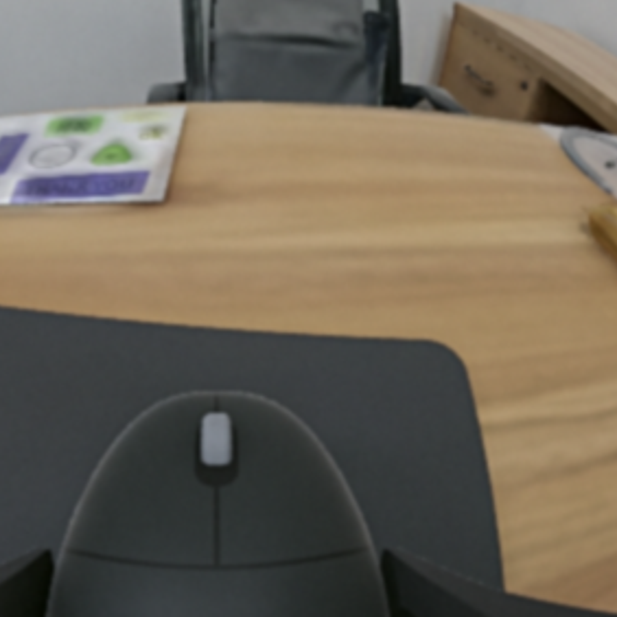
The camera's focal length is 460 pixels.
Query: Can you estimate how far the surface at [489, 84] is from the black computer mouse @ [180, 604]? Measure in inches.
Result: 43.0
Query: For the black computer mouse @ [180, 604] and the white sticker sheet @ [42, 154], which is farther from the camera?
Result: white sticker sheet
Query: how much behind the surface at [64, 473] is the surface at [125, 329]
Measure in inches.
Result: 1.9
